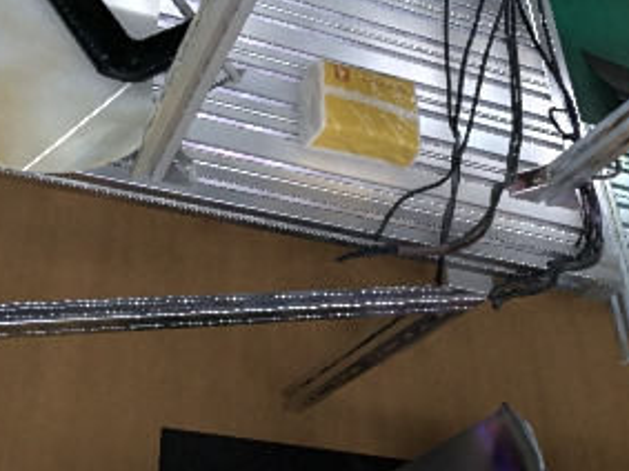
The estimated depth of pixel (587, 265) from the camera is 37.6 in.
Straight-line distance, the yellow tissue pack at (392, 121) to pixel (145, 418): 31.6 in.
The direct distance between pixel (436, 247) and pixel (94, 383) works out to 30.7 in.
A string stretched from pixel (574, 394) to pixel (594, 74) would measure 34.9 in.
